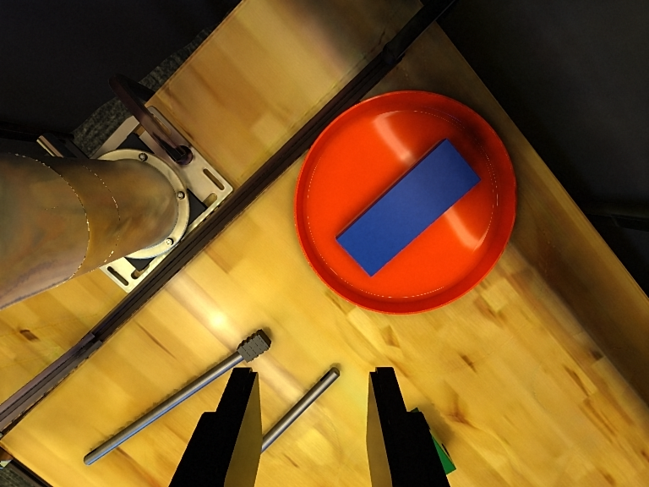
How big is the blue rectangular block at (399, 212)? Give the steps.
Real size ≈ 15.9 cm
Edges: (351, 256), (462, 157)
Apparent size = √((462 − 351)² + (256 − 157)²) = 149 px
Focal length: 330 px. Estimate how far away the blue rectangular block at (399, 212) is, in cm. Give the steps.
Distance = focal length × real size / apparent size = 330 × 15.9 / 149 = 35.2 cm
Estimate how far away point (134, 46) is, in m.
0.917
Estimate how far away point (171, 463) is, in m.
0.458
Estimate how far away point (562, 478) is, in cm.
47.2
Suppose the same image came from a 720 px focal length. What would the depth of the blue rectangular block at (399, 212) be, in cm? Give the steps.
Distance = focal length × real size / apparent size = 720 × 15.9 / 149 = 76.8 cm
